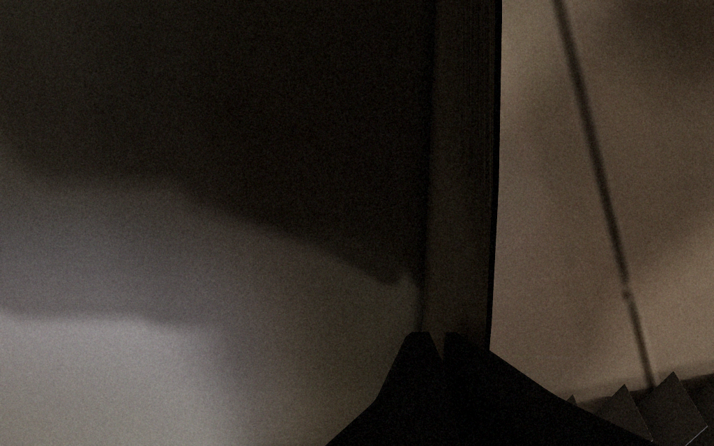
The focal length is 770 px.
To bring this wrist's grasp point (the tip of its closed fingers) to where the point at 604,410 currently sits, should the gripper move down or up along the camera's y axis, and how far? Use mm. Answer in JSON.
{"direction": "down", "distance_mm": 54}

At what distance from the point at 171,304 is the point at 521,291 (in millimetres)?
185

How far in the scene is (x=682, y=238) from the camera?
0.282 meters

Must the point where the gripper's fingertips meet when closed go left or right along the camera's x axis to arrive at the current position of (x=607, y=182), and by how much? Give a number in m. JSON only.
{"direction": "right", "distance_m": 0.077}

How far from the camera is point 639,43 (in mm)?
250

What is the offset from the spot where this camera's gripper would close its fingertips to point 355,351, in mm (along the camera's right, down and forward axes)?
(-12, 1, 20)

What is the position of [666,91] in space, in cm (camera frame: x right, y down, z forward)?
(10.4, -4.4, 25.7)

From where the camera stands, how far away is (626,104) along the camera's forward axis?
0.259 meters

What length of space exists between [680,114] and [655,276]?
0.063m

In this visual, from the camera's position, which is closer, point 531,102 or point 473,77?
point 473,77

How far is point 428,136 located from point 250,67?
2.9 cm

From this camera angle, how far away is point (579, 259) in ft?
0.936

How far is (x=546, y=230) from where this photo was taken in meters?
0.280

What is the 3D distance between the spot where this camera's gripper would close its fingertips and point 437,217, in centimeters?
2.3

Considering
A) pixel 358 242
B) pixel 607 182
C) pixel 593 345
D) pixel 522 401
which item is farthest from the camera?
pixel 593 345

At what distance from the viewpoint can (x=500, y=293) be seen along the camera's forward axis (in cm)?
29.1

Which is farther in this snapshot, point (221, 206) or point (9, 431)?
point (9, 431)

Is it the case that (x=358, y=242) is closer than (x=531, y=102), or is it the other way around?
(x=358, y=242)

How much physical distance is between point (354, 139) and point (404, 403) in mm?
53

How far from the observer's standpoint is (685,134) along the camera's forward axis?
0.264 meters

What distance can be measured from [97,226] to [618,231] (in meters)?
0.207

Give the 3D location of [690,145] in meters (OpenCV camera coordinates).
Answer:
(0.116, -0.027, 0.266)

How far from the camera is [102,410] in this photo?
0.466 feet

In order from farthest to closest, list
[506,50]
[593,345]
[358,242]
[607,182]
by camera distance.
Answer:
[593,345], [607,182], [506,50], [358,242]

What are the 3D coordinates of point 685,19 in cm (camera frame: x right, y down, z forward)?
(10.6, -6.5, 24.7)

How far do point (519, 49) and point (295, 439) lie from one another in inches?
6.21

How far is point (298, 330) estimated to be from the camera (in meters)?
0.134
